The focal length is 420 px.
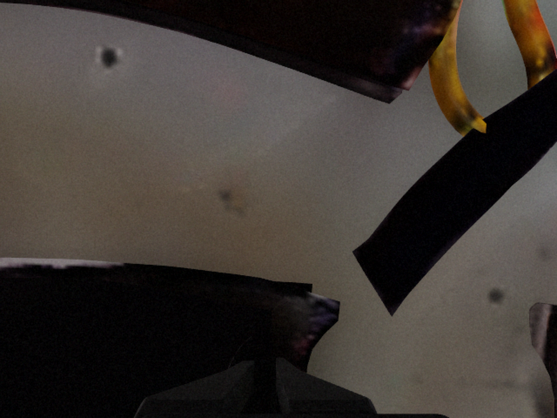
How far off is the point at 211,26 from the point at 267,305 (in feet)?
0.384

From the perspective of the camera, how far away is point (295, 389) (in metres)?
0.105

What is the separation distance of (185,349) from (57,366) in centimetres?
5.1

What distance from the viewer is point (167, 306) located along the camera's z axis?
16.7 centimetres

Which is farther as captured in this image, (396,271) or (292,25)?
(396,271)

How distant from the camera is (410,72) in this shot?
0.163 metres

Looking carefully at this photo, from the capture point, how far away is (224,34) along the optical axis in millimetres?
168

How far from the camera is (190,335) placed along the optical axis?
0.166 m

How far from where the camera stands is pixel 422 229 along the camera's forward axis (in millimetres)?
184

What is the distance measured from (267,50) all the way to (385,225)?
9.0 cm

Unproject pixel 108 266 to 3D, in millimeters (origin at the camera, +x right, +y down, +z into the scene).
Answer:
(-73, 24, 179)

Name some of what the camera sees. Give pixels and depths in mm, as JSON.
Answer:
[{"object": "twisted black strip", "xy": [410, 219], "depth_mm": 184}]

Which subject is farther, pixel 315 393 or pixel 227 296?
pixel 227 296

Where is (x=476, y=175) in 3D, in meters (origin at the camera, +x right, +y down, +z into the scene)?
(0.085, -0.014, 0.179)

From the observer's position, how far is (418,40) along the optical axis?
16.2cm

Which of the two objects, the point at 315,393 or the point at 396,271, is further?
the point at 396,271

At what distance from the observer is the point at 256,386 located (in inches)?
6.15
